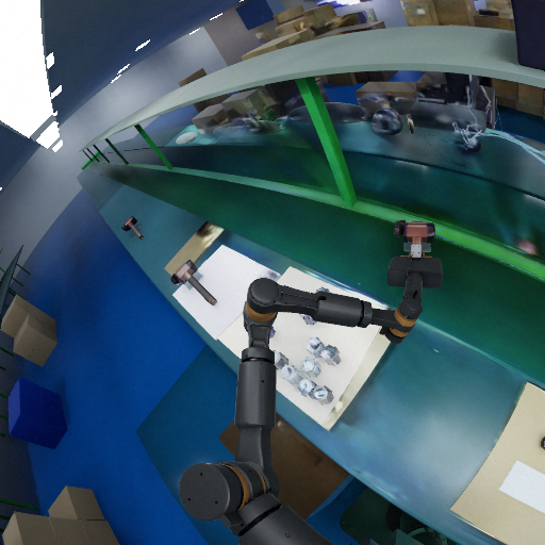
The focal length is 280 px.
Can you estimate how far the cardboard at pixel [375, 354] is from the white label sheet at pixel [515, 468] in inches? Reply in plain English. It's about 20.9 inches.
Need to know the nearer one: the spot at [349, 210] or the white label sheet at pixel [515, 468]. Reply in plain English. That's the white label sheet at pixel [515, 468].
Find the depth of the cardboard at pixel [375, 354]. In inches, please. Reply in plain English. About 28.6 inches from the camera.
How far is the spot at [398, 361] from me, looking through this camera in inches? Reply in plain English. Its depth is about 27.1 inches.
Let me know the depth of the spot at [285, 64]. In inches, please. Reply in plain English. The camera is 25.4 inches from the spot at [285, 64].
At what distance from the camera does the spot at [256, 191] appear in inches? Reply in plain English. 59.2 inches from the camera.
